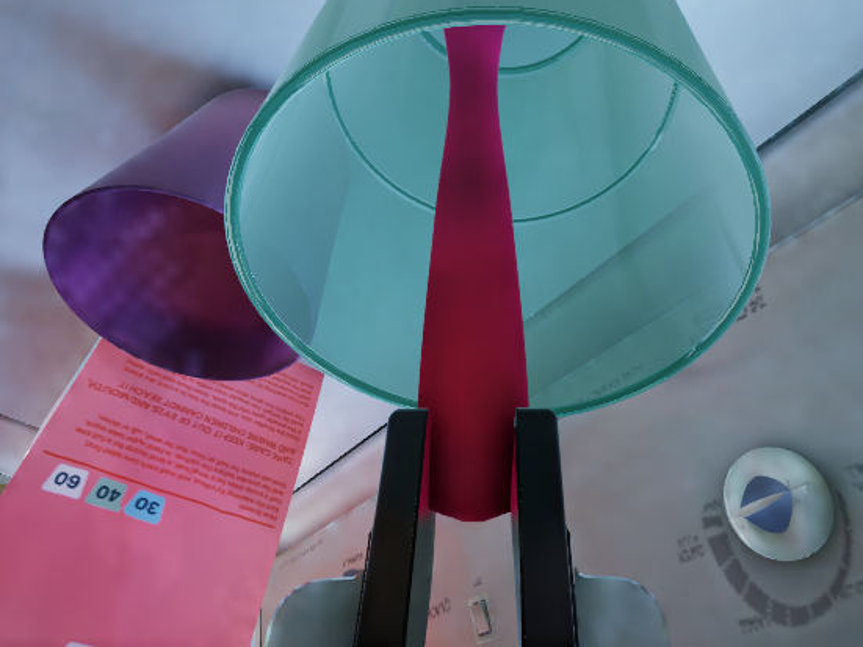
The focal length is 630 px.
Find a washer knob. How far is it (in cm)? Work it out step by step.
Location: (793, 527)
Edges: (778, 448), (778, 560)
Size in pixels = 560 - 448 = 112 px
True size: about 3.9 cm
Distance = focal length * true size / size in pixels = 630 * 3.9 / 112 = 21.9 cm
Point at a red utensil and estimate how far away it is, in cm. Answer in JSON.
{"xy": [476, 437], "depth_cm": 10.8}
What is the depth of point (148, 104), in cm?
22.9
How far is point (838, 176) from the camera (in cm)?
24.4
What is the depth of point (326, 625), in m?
0.084
